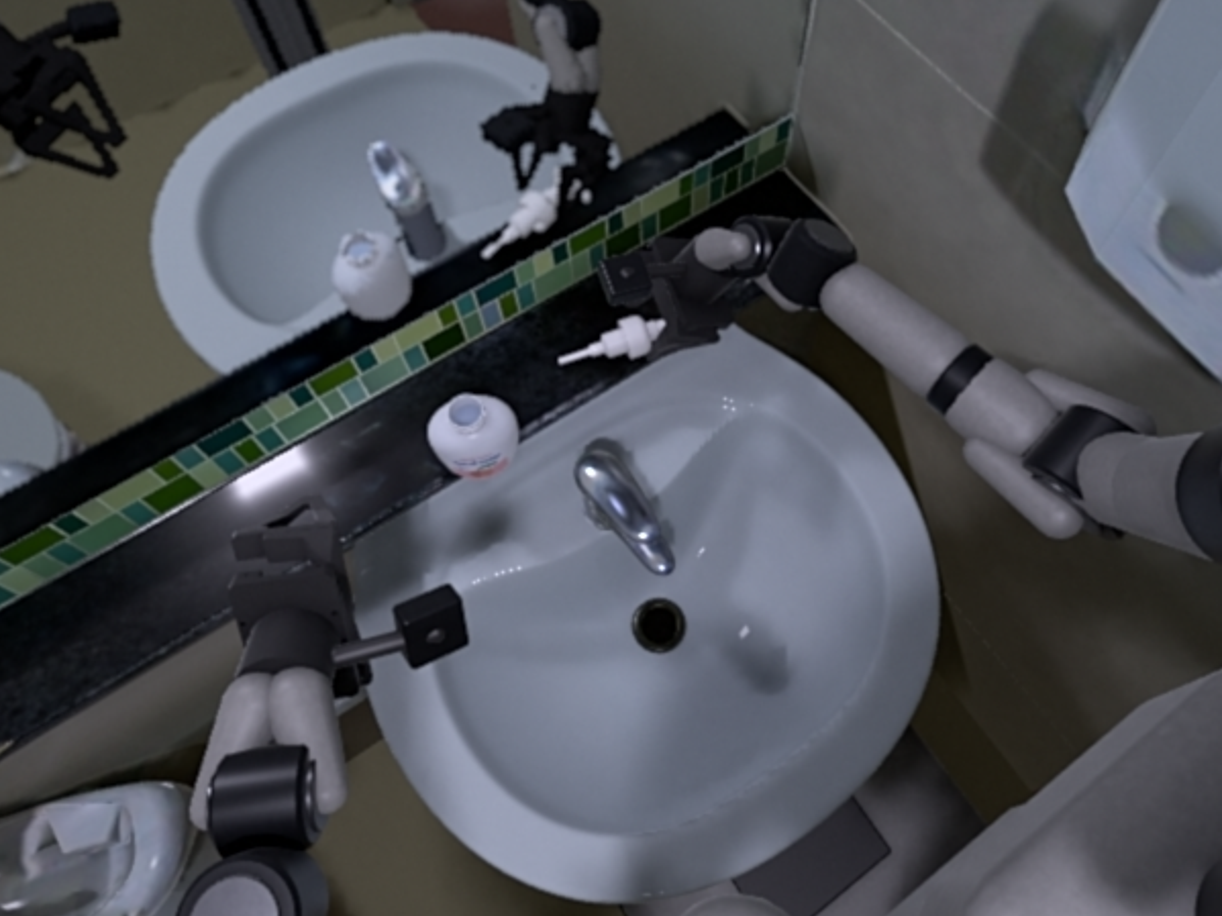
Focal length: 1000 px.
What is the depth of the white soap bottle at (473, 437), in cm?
94.4
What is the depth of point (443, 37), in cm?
74.2
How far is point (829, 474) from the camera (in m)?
1.112
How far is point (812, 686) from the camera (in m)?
1.055
